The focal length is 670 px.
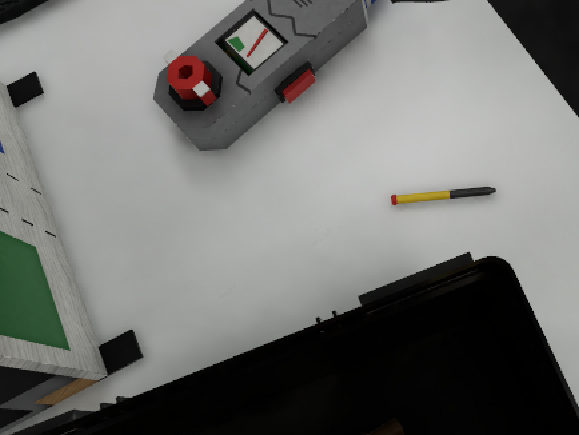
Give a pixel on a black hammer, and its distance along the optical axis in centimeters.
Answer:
(16, 7), 66.6 centimeters

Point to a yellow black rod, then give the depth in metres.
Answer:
(452,192), 0.517 metres

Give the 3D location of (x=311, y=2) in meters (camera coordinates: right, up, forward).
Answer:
(0.019, 0.180, 0.558)

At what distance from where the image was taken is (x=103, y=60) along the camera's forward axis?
2.111 ft

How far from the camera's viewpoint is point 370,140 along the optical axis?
1.821 feet

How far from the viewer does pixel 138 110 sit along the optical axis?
0.617 m

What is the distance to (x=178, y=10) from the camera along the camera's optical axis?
2.107ft

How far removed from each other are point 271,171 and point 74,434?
0.845 feet

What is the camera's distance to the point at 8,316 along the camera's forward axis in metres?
0.448

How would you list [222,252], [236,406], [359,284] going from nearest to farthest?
[236,406], [359,284], [222,252]

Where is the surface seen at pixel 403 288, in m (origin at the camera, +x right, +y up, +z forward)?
(0.064, -0.040, 0.373)

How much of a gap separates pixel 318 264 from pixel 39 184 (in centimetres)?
26.2

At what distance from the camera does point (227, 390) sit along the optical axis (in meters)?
0.422

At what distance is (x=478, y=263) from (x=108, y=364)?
320 millimetres

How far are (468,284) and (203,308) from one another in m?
0.240

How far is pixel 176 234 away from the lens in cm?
57.0

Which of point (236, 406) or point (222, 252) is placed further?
point (222, 252)

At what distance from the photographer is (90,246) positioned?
585 mm

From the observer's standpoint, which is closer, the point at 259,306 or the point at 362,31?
the point at 259,306
